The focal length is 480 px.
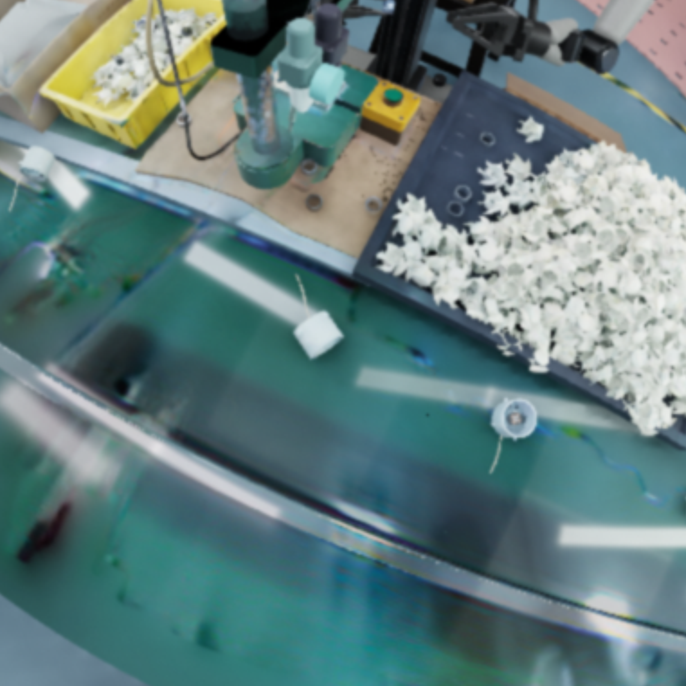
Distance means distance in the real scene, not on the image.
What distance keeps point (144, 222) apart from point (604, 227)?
650 mm

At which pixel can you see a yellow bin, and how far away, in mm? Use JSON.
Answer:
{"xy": [117, 31], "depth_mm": 668}

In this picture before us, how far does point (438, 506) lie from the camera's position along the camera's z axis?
612 mm

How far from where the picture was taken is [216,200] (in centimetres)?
66.4

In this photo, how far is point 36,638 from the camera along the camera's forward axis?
3.853ft

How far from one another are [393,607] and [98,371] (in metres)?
0.518

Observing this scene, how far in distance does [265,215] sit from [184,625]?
22.77 inches

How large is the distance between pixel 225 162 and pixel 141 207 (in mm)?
144

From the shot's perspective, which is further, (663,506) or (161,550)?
(663,506)

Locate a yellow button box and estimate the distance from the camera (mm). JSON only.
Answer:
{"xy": [393, 117], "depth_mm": 641}

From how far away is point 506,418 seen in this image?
24.54 inches

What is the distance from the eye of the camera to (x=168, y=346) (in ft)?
2.082

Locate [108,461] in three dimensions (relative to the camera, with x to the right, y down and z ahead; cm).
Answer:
(-31.7, 15.5, 58.6)

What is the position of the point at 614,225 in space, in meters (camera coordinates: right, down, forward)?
(0.377, -0.170, 0.589)

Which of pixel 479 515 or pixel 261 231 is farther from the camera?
pixel 261 231

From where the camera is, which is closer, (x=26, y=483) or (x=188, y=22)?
(x=26, y=483)

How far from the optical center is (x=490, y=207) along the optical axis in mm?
647

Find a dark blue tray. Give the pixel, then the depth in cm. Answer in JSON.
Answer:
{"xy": [440, 168], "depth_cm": 67.5}

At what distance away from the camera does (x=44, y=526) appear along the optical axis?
56.2 cm

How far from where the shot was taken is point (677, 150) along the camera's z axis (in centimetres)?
161.5
